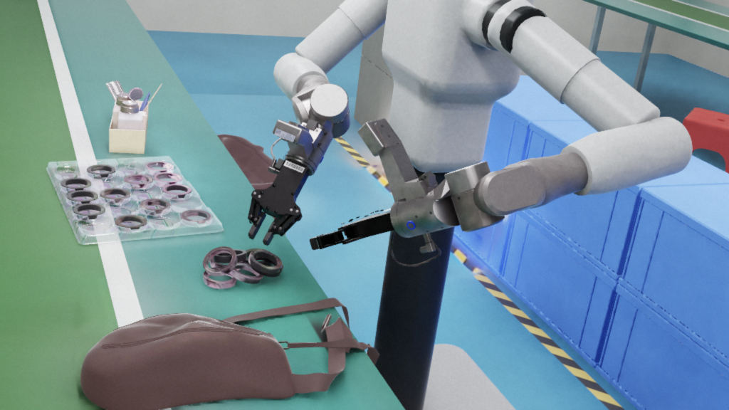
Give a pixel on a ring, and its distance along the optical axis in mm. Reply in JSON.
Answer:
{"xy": [278, 267], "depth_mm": 1437}

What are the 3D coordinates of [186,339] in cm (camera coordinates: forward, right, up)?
(112.2, -23.0, -17.3)

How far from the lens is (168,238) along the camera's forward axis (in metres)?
1.558

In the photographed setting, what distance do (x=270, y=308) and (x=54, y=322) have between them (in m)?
0.321

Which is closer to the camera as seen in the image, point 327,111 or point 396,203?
point 396,203

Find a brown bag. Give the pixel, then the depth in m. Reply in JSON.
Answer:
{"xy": [168, 371], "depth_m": 1.099}

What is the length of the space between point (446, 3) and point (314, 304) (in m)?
0.556

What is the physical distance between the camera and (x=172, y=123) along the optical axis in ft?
7.056

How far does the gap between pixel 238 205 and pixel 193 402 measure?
666 mm

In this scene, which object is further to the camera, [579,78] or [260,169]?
[260,169]

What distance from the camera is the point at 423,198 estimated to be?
118.8 cm

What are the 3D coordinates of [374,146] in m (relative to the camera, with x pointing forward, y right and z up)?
(1.216, 0.014, 0.082)

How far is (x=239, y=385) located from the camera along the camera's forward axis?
113.9 cm

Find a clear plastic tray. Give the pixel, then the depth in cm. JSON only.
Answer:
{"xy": [86, 228], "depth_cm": 154.6}

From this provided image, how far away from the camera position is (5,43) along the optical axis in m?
2.671

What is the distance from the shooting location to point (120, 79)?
2.455 meters

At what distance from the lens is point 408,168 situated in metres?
1.224

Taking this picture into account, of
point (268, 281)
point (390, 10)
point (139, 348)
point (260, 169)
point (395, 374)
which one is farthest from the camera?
point (260, 169)

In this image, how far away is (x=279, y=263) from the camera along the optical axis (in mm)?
1451

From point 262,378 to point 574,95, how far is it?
24.90 inches
